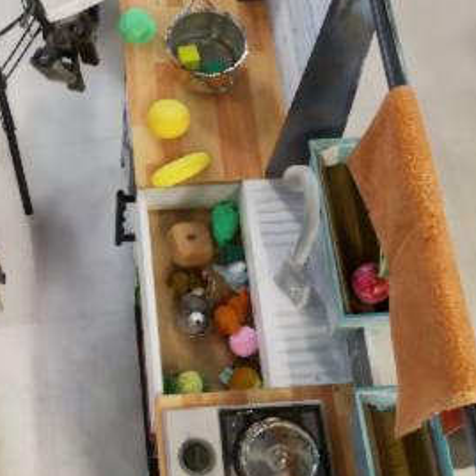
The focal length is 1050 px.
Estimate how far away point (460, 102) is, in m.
2.37
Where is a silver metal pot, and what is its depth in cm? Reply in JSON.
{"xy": [212, 32], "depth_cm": 173.2}
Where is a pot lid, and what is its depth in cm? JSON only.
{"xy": [279, 443], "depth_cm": 135.4}
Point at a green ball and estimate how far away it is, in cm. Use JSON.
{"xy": [141, 27], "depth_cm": 167.5}
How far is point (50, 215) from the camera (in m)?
2.21
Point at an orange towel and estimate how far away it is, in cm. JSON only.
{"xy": [425, 288], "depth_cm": 100.4}
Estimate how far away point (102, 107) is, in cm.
233.8
